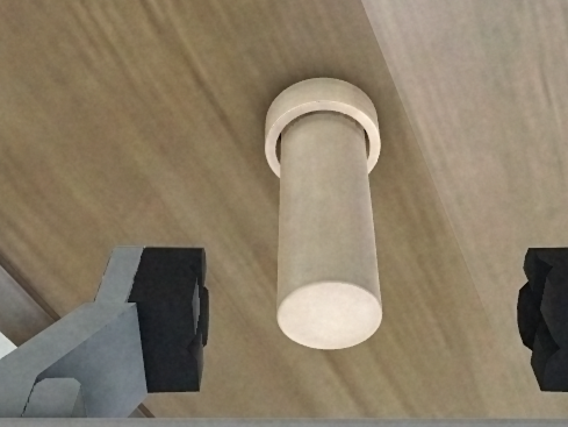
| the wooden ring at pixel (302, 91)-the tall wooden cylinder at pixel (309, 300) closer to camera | the tall wooden cylinder |
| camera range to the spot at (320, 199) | 23cm |
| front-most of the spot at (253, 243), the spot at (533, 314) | the spot at (533, 314) |
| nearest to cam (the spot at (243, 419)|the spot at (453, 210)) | the spot at (243, 419) |
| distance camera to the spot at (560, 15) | 25cm |
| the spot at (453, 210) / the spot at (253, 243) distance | 8cm |
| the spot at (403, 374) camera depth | 39cm |
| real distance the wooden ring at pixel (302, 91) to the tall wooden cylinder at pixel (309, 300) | 8cm |
